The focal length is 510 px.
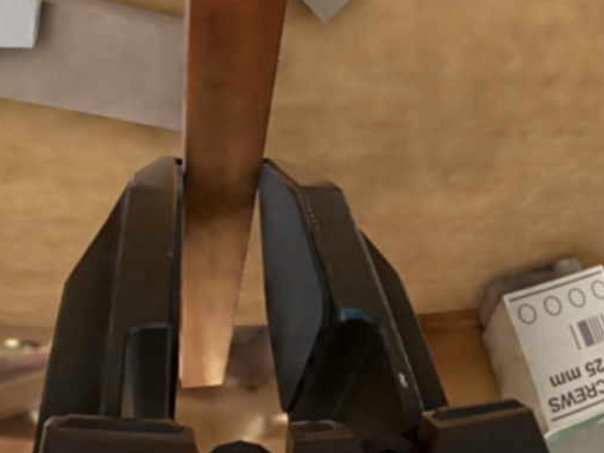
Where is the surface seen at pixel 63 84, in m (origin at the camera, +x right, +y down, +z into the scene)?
(-0.076, -0.046, 0.147)

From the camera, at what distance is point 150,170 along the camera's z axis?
86 mm

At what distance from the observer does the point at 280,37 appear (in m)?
0.08

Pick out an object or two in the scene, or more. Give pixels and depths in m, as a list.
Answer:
- white box [543,323]: 0.290 m

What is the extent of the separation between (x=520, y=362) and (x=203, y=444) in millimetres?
193

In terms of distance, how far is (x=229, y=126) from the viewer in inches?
3.64

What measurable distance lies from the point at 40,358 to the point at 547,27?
316mm

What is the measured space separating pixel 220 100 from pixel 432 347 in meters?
0.29

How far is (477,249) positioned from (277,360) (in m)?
0.24

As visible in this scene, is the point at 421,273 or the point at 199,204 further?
the point at 421,273

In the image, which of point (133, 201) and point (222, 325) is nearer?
point (133, 201)

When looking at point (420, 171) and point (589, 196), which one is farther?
point (589, 196)

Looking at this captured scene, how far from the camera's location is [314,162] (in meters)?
0.21

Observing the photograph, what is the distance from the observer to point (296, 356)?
7.2 centimetres

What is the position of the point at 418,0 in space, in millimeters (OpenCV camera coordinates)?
(43, -76, 161)

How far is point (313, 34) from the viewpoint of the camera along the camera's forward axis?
0.540 ft

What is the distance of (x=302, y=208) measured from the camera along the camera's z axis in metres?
0.08

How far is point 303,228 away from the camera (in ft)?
0.24
